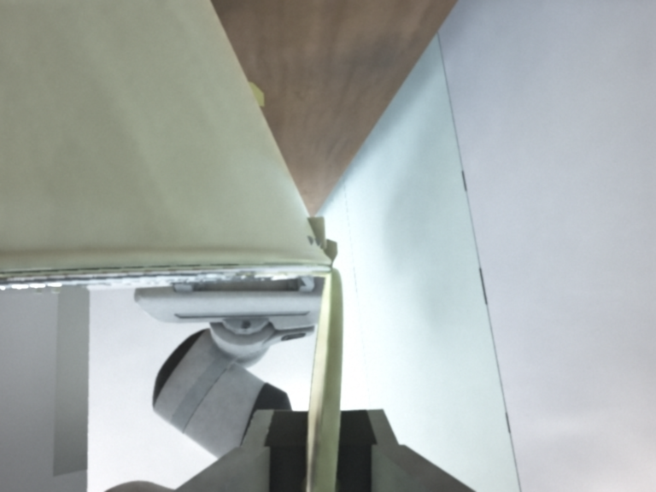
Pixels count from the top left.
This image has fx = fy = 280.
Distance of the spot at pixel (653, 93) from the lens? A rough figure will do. Approximately 14 cm.
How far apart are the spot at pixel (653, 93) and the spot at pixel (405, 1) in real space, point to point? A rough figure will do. Approximately 14 cm.
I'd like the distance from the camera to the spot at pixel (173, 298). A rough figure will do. Approximately 26 cm.
